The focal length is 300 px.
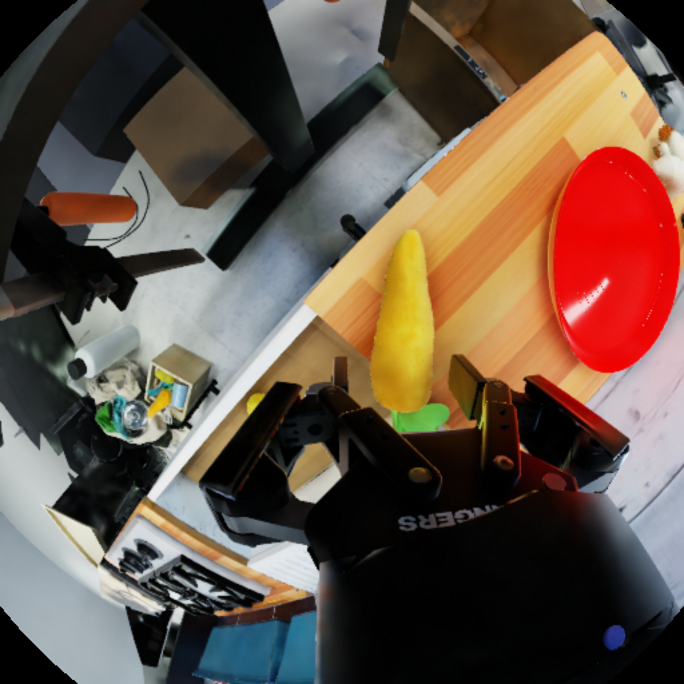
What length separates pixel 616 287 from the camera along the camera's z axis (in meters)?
0.167

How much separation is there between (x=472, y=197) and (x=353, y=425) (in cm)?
15.5

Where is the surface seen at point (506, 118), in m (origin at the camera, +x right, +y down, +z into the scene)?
(0.109, -0.148, 0.136)

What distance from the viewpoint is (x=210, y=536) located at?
305 mm

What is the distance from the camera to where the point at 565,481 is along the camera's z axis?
0.065 metres

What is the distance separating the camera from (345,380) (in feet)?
0.437

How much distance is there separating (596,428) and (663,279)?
9.79 inches

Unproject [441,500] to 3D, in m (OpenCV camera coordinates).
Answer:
(0.026, 0.041, 0.067)

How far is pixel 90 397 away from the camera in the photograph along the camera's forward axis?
789 millimetres

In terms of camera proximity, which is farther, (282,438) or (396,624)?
(282,438)

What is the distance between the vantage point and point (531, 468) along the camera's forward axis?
0.073 metres

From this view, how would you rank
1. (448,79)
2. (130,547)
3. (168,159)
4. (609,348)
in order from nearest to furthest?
(609,348) → (130,547) → (448,79) → (168,159)

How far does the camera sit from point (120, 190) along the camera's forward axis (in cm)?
63.1

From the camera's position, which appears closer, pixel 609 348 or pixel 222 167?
pixel 609 348

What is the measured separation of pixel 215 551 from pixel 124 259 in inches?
13.88

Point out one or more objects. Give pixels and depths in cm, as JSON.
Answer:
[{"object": "red plate", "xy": [635, 286], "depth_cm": 16.6}, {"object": "yellow carrot", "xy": [394, 364], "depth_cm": 16.0}, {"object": "hob", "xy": [167, 561], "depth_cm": 29.8}]

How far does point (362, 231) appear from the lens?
1.048ft

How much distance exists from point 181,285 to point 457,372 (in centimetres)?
79.6
